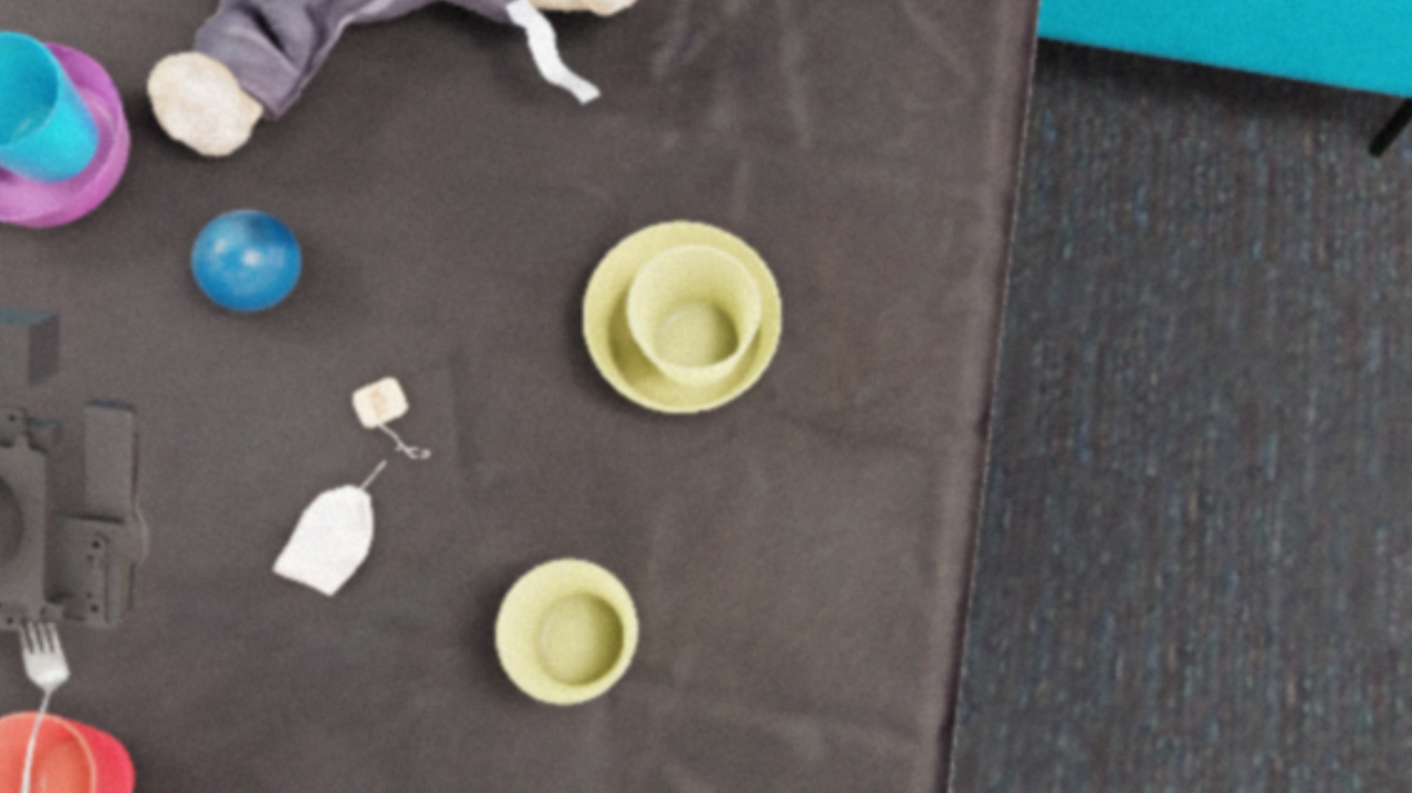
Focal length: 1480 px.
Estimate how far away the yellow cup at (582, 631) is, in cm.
79.7
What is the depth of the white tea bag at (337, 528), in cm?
84.9
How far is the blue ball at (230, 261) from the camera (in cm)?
83.8
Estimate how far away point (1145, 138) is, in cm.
159.6
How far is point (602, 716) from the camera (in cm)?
86.6
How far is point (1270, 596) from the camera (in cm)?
146.1
